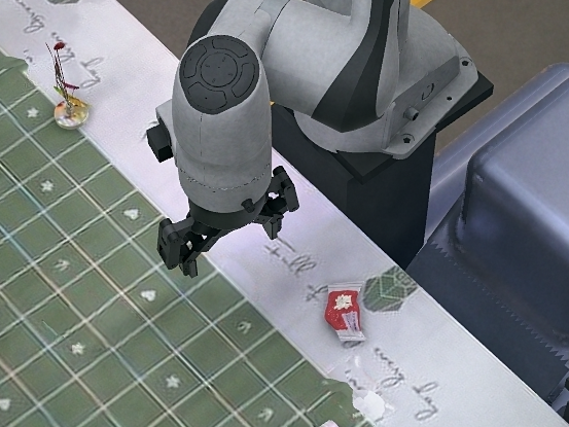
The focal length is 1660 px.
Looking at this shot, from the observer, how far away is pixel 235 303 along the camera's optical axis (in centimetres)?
182.4

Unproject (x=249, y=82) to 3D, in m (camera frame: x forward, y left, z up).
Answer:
(1.408, 0.030, 0.111)

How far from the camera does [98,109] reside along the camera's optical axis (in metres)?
1.97

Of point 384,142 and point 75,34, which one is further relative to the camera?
point 75,34

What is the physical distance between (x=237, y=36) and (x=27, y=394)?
53.5cm

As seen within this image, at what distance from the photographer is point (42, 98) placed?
1975 millimetres

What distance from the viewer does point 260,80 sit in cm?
141.3

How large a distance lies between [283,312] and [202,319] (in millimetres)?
89

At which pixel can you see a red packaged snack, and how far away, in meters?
(347, 315), 1.803 meters

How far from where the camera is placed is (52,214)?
1887 mm

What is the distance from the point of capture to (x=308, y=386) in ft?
5.80

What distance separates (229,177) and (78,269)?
40.9cm

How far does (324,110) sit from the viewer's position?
147.5cm

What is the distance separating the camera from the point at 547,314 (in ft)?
6.41

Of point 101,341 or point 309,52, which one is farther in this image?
point 101,341

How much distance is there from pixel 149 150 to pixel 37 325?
25.6 centimetres

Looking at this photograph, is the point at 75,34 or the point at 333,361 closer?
the point at 333,361

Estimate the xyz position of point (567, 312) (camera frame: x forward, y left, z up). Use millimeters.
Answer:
(1914, -325, -114)
